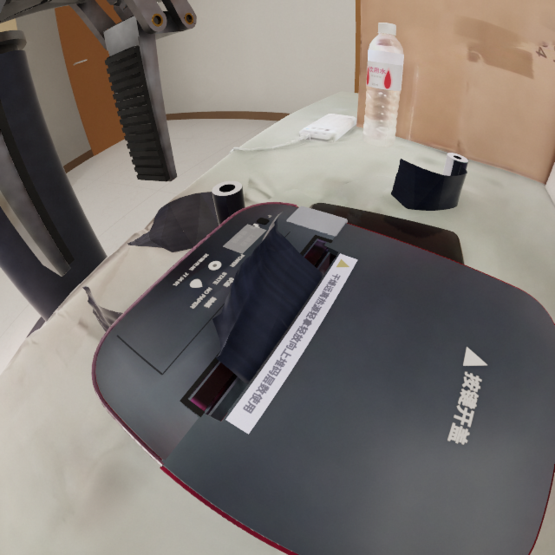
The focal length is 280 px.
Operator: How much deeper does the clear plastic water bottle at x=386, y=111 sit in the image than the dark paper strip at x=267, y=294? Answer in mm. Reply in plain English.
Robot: Something like 303 millimeters.
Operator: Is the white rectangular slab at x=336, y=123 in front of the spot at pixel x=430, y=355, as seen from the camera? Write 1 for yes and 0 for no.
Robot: 0
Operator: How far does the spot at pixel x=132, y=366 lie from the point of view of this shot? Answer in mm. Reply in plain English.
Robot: Around 79 millimeters.
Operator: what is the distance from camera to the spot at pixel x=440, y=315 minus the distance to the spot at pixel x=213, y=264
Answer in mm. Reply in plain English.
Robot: About -23 millimeters.
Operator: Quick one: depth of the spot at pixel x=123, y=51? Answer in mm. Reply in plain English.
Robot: That's 72 millimeters.
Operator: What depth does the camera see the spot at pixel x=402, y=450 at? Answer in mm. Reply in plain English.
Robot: About 58 millimeters.
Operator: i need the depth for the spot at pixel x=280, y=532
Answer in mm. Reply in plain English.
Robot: That's 46 millimeters.
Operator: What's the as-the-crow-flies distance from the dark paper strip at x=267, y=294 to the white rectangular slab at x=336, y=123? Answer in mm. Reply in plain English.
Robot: Somewhere around 528 millimeters.
